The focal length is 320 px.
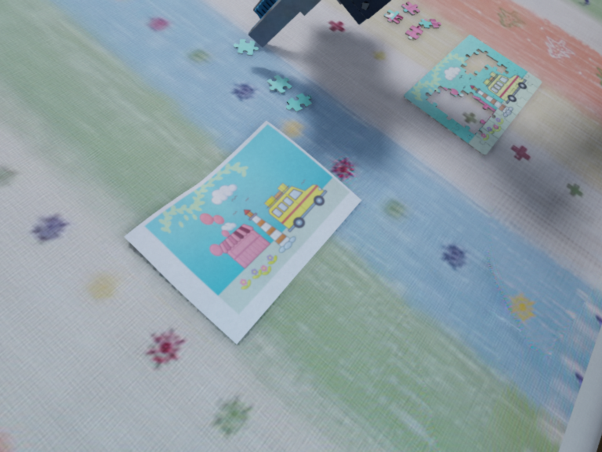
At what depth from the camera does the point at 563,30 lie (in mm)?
429

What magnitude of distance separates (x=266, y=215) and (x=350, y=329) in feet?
0.35

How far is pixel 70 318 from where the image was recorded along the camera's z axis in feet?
0.68

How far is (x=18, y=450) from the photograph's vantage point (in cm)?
17.8

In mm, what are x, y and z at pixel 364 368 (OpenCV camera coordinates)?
(43, 97, 222)

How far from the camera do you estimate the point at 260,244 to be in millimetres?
246

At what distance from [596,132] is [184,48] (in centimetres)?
44.3

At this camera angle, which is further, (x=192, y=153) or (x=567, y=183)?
(x=567, y=183)

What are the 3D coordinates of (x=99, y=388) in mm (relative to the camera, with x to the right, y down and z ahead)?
(-122, 98, 195)

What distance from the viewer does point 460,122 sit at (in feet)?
1.09

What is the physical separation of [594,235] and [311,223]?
0.860ft

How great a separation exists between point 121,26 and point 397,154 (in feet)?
0.97

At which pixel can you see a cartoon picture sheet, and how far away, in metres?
[238, 213], 0.254 metres

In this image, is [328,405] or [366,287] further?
[366,287]

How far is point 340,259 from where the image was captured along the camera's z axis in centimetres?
25.2

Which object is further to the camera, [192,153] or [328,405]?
[192,153]

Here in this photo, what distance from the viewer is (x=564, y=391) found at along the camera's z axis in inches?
9.27

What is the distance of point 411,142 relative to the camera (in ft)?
1.02
